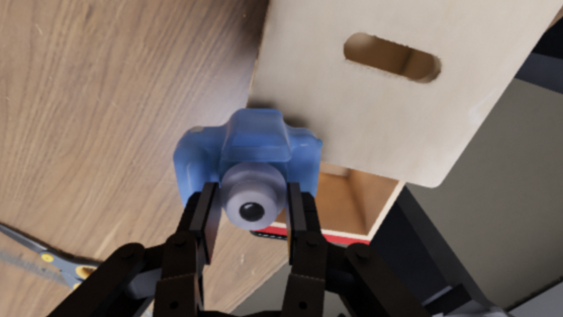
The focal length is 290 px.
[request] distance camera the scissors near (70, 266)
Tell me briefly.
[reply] Roughly 38.1 cm from the viewpoint.
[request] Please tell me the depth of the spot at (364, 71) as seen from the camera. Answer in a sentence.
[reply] It's 17.3 cm away.
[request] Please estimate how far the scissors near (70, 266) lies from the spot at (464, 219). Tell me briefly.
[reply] About 170.9 cm, straight-line.
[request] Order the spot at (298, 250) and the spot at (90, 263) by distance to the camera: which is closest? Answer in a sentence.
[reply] I'd say the spot at (298, 250).
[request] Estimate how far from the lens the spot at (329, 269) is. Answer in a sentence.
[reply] It's about 11.1 cm away.
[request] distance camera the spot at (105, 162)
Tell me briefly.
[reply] Roughly 31.9 cm from the viewpoint.
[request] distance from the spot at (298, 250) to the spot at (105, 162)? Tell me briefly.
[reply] Somewhere around 29.3 cm.
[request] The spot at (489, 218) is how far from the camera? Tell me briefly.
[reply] 155.3 cm or so.
